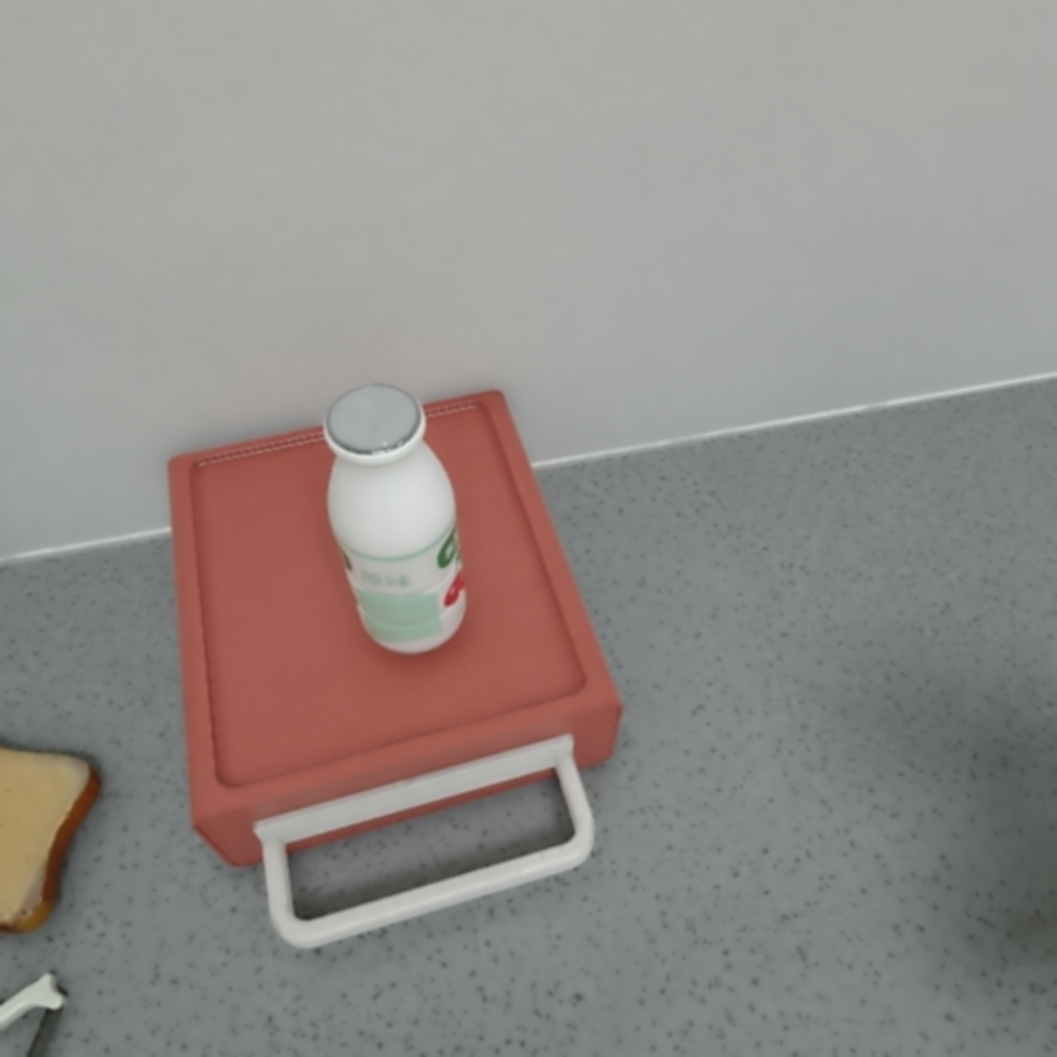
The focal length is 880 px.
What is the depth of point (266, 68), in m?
0.347
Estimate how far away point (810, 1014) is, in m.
0.398
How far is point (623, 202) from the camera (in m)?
0.435
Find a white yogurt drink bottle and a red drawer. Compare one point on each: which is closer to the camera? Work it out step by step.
White yogurt drink bottle: at (369, 492), depth ≈ 32.6 cm
Red drawer: at (372, 725), depth ≈ 39.8 cm
Comparison: 32.6 < 39.8
Answer: white yogurt drink bottle
